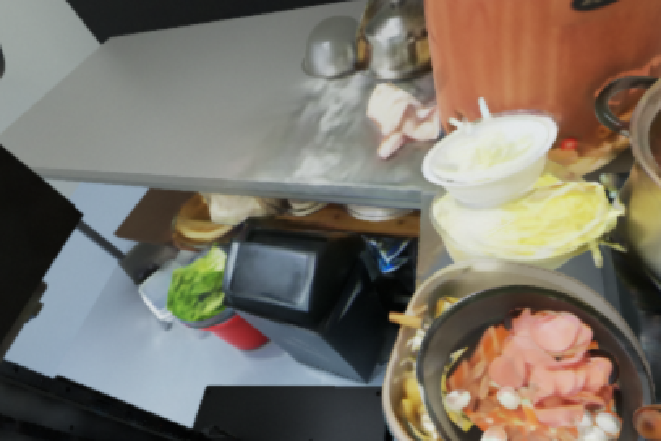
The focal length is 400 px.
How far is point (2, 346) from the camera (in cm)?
30.9
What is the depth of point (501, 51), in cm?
50.9
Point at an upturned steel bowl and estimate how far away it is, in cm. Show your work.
Position in the image: (328, 34)
Edge pixels: (327, 76), (332, 16)
Span in pixels = √((332 - 327)² + (76 - 16)²) = 60 px
True span ≈ 16.4 cm
Depth = focal length × true span / span in pixels = 400 × 16.4 / 60 = 109.3 cm
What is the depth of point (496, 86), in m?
0.55
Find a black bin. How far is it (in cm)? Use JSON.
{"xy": [355, 329], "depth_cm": 116.2}
